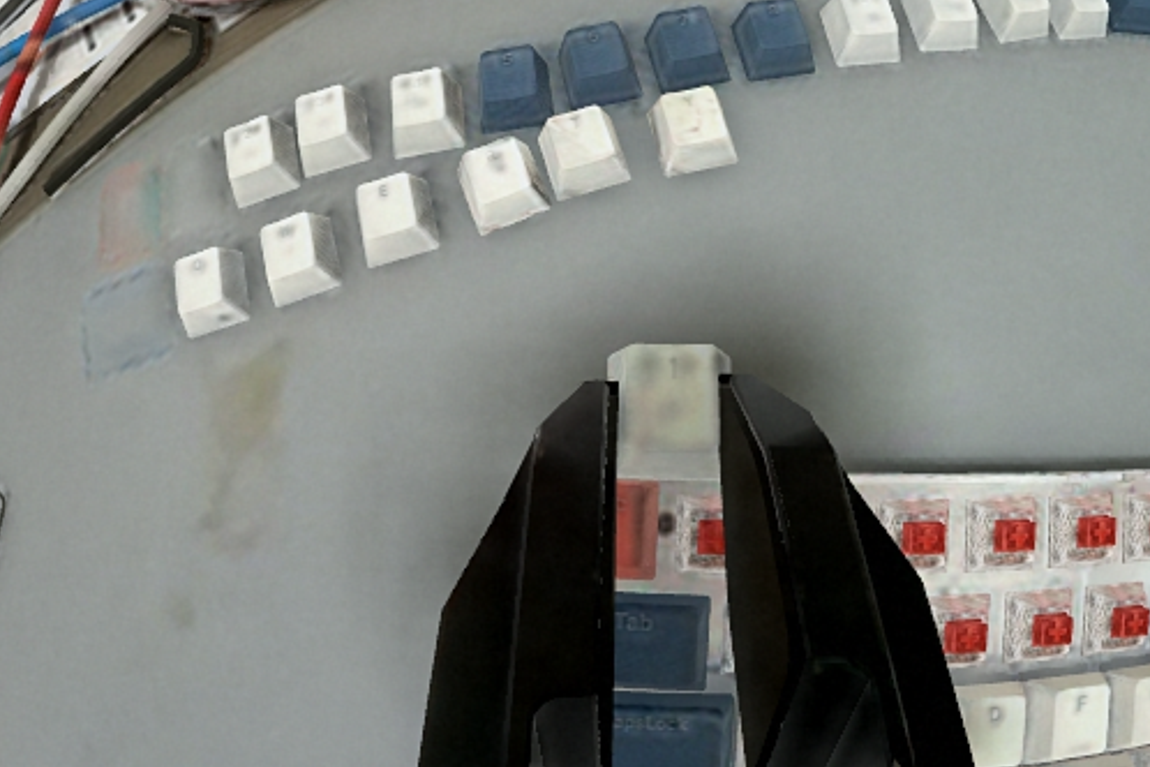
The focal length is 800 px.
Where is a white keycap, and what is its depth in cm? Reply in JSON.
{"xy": [585, 149], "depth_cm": 17.9}
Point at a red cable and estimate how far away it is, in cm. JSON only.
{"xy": [33, 35], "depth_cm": 18.6}
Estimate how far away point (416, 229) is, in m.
0.17
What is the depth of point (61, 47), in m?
0.20
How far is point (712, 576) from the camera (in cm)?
14.5
